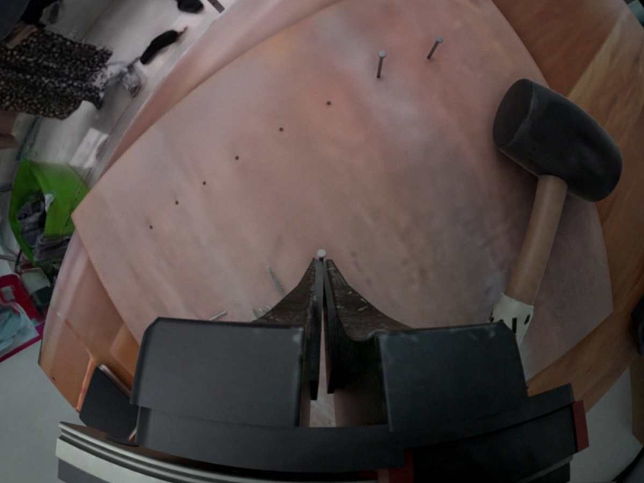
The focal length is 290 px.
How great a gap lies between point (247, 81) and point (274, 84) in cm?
1.9

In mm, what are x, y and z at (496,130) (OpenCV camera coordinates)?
(105, -67, 145)

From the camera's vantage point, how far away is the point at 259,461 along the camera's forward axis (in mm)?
23

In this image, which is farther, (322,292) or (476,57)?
(476,57)

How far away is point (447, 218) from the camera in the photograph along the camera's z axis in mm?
170

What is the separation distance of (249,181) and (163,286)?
0.106m

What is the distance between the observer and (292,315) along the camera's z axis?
3.17 inches

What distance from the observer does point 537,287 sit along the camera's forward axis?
0.132 metres

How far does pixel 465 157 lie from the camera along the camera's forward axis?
0.162 m

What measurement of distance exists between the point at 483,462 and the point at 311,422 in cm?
22.2

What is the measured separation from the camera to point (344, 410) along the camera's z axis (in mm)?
71

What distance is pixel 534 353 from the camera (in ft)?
0.590

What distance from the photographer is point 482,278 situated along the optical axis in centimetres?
17.4

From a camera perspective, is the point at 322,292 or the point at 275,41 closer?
the point at 322,292

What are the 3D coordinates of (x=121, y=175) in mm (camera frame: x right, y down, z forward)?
(-155, -51, 184)

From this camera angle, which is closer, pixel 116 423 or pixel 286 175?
pixel 286 175

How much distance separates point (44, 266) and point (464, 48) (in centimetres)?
151.5

